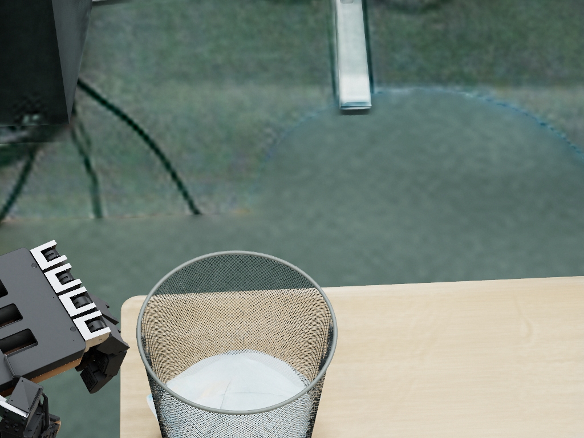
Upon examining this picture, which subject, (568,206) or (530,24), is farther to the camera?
(530,24)

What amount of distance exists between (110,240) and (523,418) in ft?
3.90

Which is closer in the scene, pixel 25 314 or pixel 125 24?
pixel 25 314

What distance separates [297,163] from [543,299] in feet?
3.47

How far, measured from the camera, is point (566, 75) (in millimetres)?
3156

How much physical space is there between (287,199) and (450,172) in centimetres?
35.5

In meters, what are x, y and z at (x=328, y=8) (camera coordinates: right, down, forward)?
(0.085, -0.493, 3.279)

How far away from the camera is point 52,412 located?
256.1 centimetres

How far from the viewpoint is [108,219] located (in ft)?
9.36

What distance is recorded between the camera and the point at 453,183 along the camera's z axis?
2940 millimetres

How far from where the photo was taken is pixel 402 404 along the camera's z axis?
1875 millimetres

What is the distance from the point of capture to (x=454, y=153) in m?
3.00

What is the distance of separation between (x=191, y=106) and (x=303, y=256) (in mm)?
476

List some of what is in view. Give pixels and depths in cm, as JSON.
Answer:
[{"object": "dark grey mesh trash bin", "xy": [145, 360], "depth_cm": 158.9}]

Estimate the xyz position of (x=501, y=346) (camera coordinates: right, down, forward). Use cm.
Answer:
(28.9, 17.6, 193.8)

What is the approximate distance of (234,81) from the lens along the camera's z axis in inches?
122.72

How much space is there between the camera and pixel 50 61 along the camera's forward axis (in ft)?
9.18

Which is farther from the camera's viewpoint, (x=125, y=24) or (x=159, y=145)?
(x=125, y=24)
